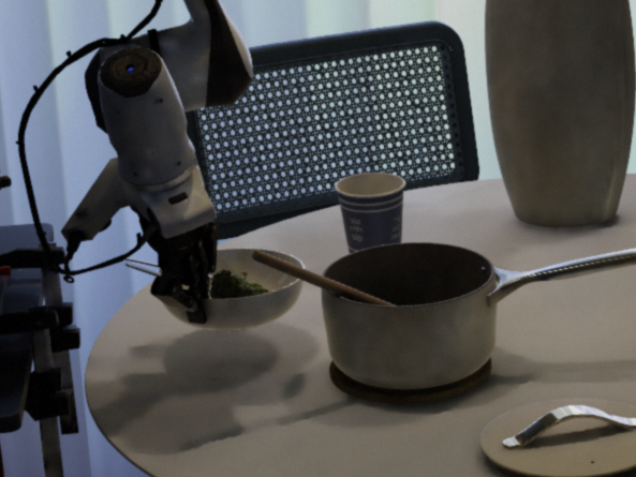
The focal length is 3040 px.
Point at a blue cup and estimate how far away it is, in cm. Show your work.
Pixel: (363, 219)
Endpoints: (342, 216), (403, 203)
Size in pixels = sqrt((403 - 342)^2 + (216 - 203)^2) = 62 px
Real size: about 7.8 cm
Depth = focal length * real size / size in pixels = 3040 * 7.8 / 62 = 382.5 cm
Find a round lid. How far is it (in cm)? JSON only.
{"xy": [547, 444], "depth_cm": 327.3}
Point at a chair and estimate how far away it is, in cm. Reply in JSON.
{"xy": [457, 77], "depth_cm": 454.1}
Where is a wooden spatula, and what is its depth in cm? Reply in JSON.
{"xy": [279, 266], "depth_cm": 338.2}
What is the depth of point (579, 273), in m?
3.472
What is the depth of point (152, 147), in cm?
331.7
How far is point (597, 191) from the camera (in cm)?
391.0
